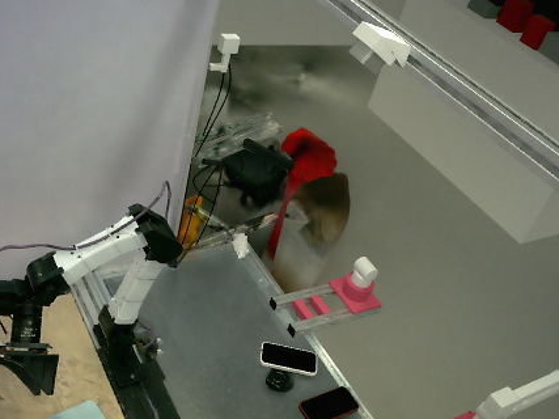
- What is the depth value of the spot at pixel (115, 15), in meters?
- 1.39m
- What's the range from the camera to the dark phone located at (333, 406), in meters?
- 1.63m
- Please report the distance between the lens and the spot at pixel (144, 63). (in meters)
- 1.50m
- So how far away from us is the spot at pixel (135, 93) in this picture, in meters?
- 1.53m
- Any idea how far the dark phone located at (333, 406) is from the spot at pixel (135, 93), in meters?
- 0.90m
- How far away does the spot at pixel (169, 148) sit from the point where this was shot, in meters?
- 1.69m
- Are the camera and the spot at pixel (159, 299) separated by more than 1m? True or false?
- true
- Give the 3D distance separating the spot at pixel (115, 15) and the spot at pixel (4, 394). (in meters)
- 0.87m
